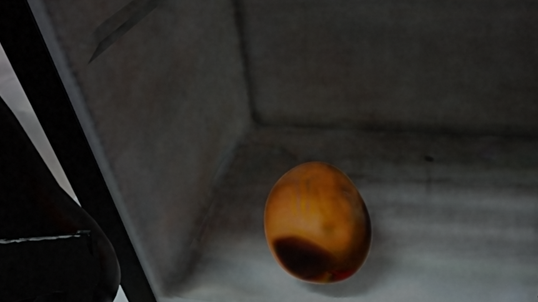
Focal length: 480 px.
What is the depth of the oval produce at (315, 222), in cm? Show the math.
True size ≈ 8.4 cm
Edges: (289, 170), (344, 280)
Size in the image = sqrt((344 - 289)^2 + (280 - 170)^2) = 123 px
Depth = focal length * true size / size in the image = 480 * 8.4 / 123 = 32.8 cm
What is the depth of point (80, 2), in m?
0.22
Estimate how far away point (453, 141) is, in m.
0.45
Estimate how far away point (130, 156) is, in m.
0.27
